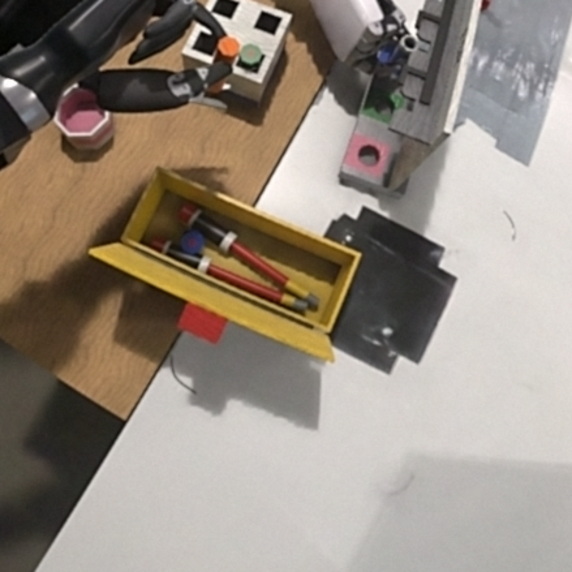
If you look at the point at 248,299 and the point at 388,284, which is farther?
the point at 388,284

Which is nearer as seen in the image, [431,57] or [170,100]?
[170,100]

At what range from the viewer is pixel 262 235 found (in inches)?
24.32

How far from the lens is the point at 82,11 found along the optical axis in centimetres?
32.8

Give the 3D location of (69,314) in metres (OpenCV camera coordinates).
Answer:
(-0.224, 0.036, 0.594)

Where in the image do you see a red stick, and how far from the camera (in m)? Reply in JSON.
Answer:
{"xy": [185, 258], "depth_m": 0.587}

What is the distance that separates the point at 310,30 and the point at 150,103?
1.098ft

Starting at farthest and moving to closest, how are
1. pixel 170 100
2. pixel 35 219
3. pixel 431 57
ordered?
pixel 35 219, pixel 431 57, pixel 170 100

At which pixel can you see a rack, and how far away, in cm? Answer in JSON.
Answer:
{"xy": [385, 154], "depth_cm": 62.4}

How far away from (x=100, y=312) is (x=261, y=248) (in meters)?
0.180

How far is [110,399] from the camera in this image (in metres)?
0.590

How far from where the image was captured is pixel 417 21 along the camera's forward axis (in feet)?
1.593

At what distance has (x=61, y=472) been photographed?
127.4cm

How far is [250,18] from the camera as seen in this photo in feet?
1.891

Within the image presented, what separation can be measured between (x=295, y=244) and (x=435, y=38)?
0.251m

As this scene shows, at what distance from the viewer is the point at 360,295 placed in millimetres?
628

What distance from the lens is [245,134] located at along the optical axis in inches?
24.92

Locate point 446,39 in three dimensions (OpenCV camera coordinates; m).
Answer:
(0.149, -0.214, 0.487)

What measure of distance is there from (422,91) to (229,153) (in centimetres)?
23.6
